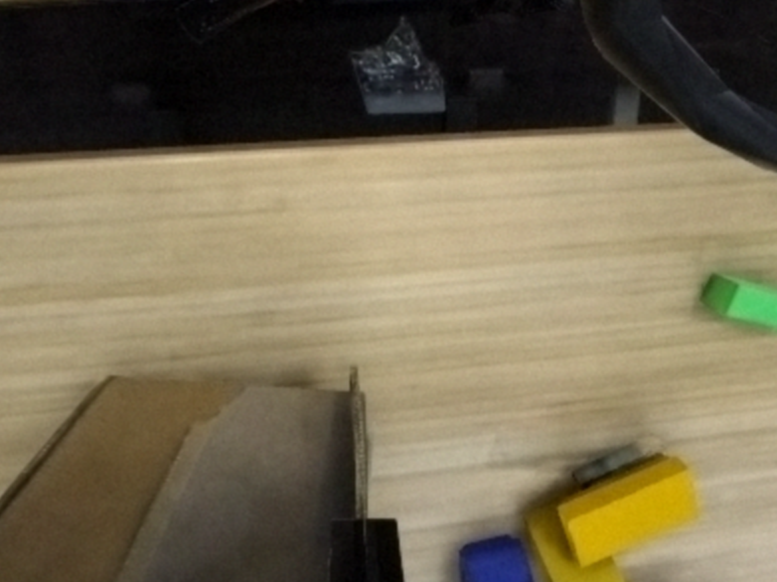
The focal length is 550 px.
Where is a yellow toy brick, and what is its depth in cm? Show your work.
Location: (660, 485)
Opposite edges: (566, 536), (691, 481)
Size in the image = √((691 − 566)² + (536 − 481)²) = 137 px
Physical size ≈ 6.5 cm
Distance = focal length × physical size / size in the image = 550 × 6.5 / 137 = 26.1 cm
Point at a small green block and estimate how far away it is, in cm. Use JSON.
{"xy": [762, 300], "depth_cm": 25.1}
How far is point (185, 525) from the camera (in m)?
0.152
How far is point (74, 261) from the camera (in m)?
0.218
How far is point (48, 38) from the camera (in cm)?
103.4
